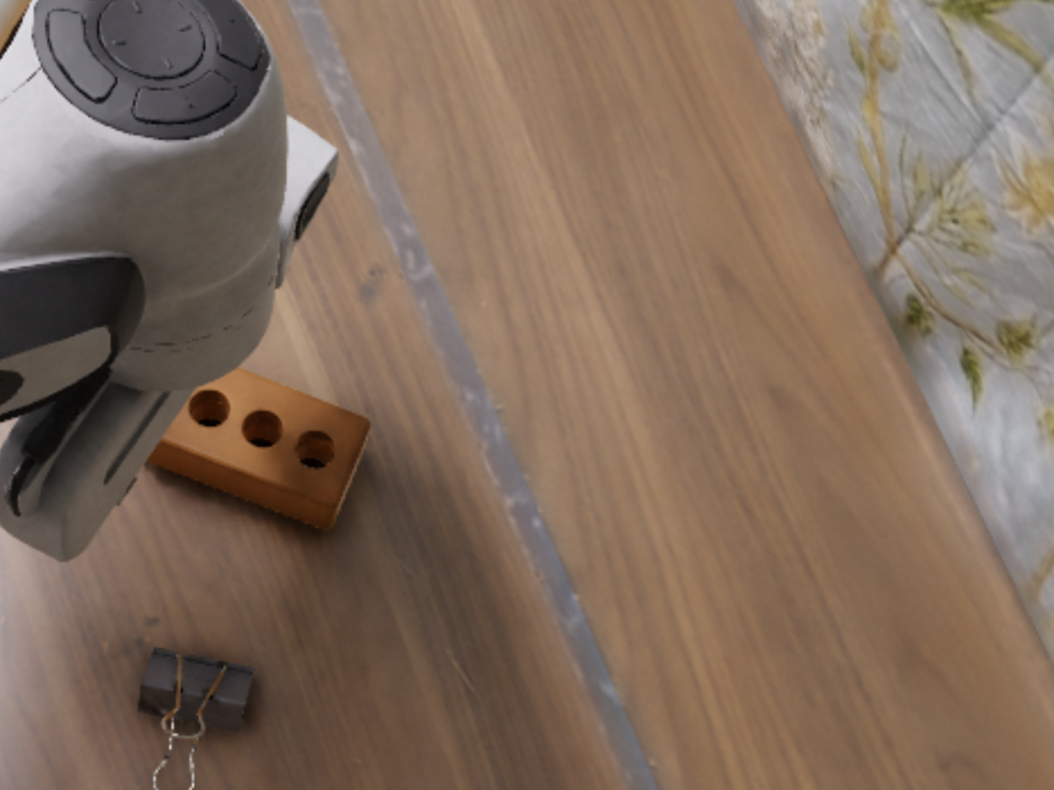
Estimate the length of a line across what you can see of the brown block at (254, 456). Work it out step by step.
Real size ≈ 6.2 cm
Edge pixels: (239, 496), (282, 386)
Size in the image = sqrt((282 - 239)^2 + (496 - 386)^2) = 118 px
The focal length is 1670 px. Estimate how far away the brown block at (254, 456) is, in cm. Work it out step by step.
Depth = focal length * real size / size in the image = 1670 * 6.2 / 118 = 87.7 cm
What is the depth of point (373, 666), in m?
0.87
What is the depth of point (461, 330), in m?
0.95
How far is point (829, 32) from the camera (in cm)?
94.6
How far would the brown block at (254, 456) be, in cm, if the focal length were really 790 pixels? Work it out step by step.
Depth = focal length * real size / size in the image = 790 * 6.2 / 118 = 41.5 cm
